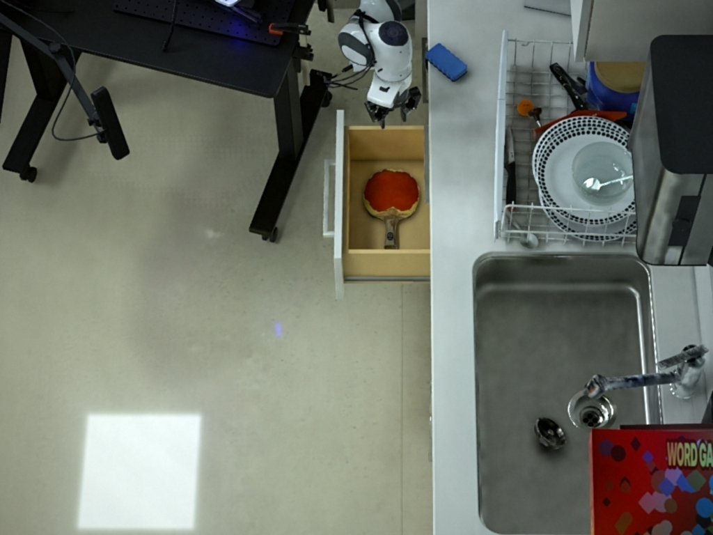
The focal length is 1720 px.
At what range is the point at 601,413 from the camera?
4083mm

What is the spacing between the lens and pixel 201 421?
4.84 m

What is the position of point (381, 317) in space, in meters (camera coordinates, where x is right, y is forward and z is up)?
(0.074, 4.994, -0.145)

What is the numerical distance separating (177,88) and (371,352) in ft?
3.67

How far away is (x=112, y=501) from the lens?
4727mm

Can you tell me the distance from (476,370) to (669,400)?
0.44m

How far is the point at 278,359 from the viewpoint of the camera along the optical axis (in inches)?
194.25

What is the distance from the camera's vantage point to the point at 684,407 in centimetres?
388.8

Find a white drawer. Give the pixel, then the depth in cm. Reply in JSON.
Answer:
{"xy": [363, 143], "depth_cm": 462.6}

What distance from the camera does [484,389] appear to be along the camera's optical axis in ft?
13.36

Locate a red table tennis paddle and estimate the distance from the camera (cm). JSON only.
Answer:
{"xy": [387, 201], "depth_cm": 461.0}

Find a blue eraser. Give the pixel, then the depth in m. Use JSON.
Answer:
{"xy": [436, 57], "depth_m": 4.363}

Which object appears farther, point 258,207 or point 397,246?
point 258,207

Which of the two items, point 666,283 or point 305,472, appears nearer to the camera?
point 666,283

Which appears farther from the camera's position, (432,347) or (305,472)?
(305,472)

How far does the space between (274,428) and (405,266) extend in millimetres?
699

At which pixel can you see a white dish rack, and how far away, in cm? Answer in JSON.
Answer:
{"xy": [498, 142], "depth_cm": 409.6}

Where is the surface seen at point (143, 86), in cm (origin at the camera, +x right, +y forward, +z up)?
(-67.4, 542.1, 57.1)

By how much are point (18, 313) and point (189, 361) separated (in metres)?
0.53

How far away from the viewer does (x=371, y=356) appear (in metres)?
4.93

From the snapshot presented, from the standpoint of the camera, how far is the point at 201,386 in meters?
4.89
